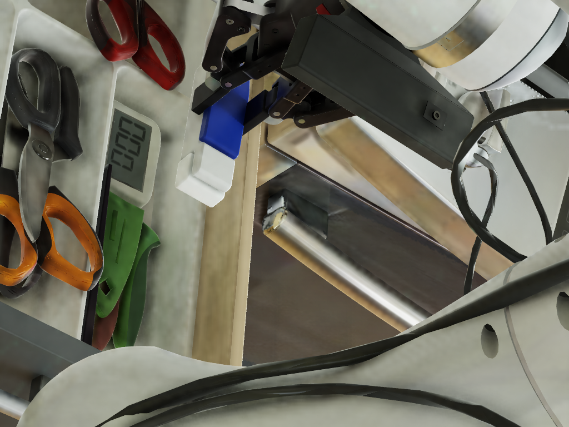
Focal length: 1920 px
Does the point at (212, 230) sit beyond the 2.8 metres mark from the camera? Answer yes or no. no
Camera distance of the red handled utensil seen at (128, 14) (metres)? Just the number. 1.49
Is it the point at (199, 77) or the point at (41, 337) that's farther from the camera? point at (199, 77)
